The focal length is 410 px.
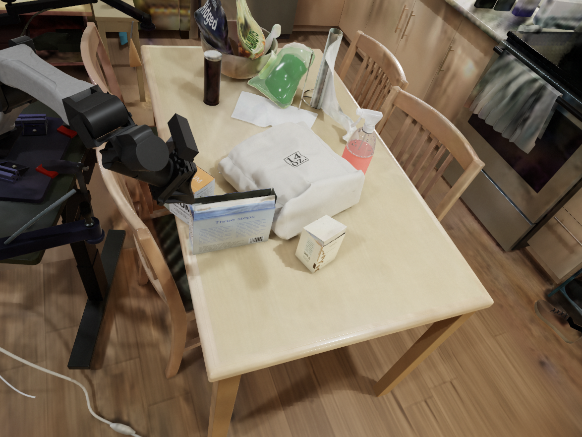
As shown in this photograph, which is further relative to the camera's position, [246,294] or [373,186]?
[373,186]

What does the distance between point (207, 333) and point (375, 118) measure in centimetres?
69.0

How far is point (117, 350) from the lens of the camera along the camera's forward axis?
1549 mm

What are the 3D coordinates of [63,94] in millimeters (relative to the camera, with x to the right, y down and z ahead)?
(-356, -194, 649)

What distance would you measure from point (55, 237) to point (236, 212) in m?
0.395

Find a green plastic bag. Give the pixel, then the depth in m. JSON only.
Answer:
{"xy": [280, 89], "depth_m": 1.426}

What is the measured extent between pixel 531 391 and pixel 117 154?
1909 mm

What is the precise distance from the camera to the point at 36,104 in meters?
1.183

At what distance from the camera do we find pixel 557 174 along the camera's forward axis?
1.903 meters

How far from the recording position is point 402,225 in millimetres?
1191

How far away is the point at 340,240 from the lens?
994 millimetres

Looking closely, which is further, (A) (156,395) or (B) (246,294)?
(A) (156,395)

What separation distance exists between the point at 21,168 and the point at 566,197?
2.175 meters

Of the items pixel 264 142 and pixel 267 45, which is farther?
pixel 267 45

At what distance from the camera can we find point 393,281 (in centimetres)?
105.1

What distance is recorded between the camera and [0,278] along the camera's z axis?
5.424 ft

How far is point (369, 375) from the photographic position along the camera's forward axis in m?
1.662

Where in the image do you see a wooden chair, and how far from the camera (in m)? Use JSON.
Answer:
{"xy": [392, 64], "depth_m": 1.637}

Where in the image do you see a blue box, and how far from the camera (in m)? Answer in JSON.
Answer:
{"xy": [209, 219], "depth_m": 0.914}

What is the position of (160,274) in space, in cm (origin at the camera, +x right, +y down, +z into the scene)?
(-31.6, 13.7, 100.0)
